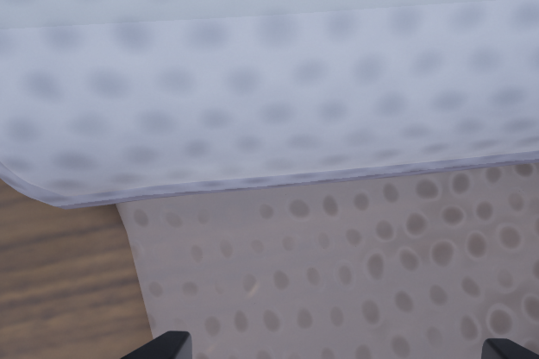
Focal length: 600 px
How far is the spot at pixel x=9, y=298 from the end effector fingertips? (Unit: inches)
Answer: 4.0
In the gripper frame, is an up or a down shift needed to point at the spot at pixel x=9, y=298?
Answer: down
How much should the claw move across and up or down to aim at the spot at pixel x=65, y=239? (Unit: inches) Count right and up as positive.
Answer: (-2.9, +0.0)
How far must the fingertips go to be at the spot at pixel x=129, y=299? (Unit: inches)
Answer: 3.0
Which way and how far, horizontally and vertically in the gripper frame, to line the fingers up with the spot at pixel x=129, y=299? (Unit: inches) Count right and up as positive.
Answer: (-2.1, -0.5)
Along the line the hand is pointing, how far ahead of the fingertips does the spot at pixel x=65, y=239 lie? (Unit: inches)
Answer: 2.6
